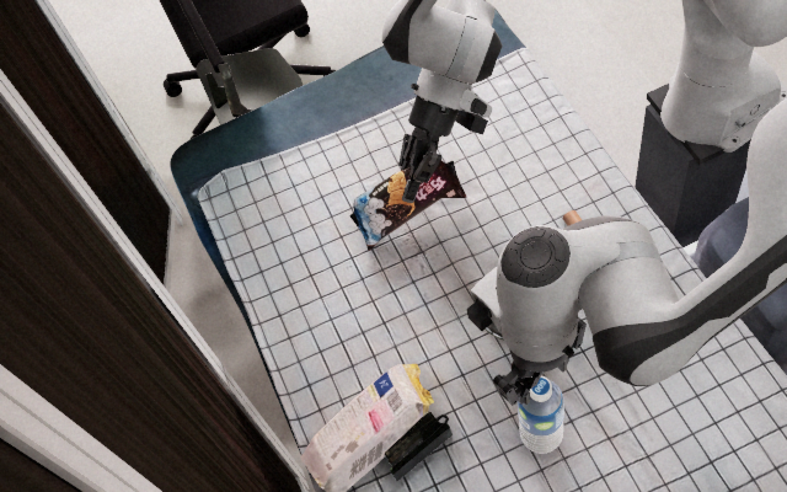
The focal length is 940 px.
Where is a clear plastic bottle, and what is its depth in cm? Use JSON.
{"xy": [541, 431], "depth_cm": 131.5}
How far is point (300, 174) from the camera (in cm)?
173.9
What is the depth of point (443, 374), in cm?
150.0
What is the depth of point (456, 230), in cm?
163.2
